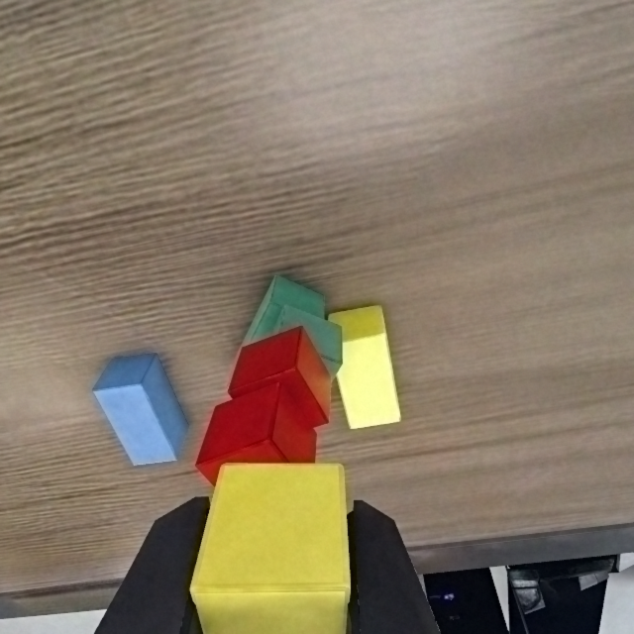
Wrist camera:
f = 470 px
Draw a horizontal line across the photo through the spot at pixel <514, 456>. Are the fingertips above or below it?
The fingertips appear below the spot at pixel <514, 456> in the photo.
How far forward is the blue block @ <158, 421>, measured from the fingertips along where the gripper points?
About 12.4cm.
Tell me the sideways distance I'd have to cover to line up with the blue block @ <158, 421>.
That's 8.1cm to the left.
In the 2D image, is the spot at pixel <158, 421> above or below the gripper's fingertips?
In the 2D image, the spot at pixel <158, 421> is above the gripper's fingertips.
